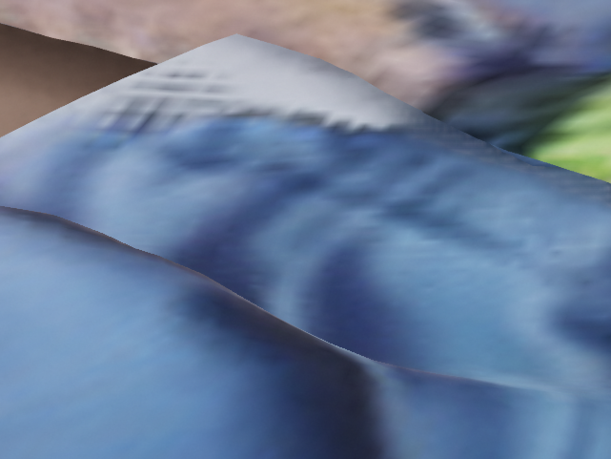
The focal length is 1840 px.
Operator: Range to the point at 559,400?
Robot: That's 25.2 cm.
Operator: How far are the point at 559,400 and the point at 133,103 from each other?
Robot: Approximately 11.5 cm.
Operator: Camera-wise, the point at 257,44 or the point at 418,330, which is closer?
Robot: The point at 418,330, I think.
Operator: Estimate depth: the point at 532,282.
Robot: That's 28.9 cm.
Operator: Work out how far the point at 482,344 is from the point at 418,330.
Robot: The distance is about 1.0 cm.
Operator: What is the depth value of the point at 133,103?
Robot: The point at 133,103 sits about 33.4 cm away.
